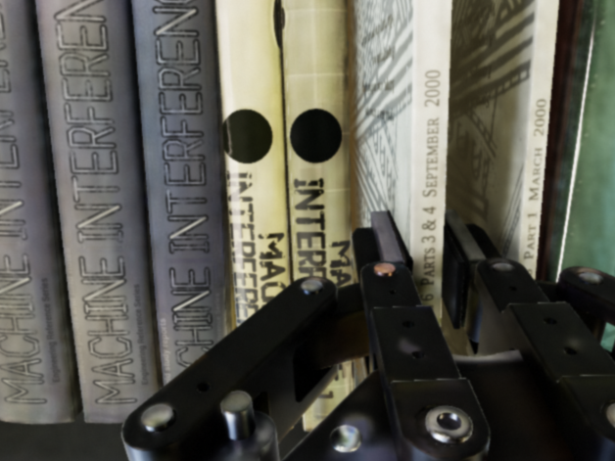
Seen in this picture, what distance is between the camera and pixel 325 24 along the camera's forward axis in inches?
8.75

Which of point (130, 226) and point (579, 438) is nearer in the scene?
point (579, 438)

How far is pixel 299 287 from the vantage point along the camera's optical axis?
119 mm

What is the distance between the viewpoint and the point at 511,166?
0.145m

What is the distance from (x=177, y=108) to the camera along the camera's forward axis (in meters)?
0.228

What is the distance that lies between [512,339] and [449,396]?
0.104ft

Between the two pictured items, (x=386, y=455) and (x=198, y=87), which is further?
(x=198, y=87)

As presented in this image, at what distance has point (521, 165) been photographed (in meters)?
0.140

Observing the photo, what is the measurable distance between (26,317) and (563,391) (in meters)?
0.239

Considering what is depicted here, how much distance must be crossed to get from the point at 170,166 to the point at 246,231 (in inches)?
1.75

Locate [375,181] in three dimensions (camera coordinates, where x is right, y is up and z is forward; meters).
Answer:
(0.025, 0.017, 0.187)

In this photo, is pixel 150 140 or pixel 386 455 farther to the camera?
pixel 150 140

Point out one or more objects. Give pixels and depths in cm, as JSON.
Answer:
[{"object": "cream volume", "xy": [260, 258], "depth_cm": 24.2}, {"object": "cream book", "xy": [316, 240], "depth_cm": 24.1}]

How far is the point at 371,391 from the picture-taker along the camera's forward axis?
0.087 meters

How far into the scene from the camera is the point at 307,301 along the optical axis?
0.372ft

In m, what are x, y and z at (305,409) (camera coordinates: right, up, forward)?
(-0.001, -0.042, 0.115)

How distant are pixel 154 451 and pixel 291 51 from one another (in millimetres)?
186

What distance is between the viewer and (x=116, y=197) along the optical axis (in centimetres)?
23.5
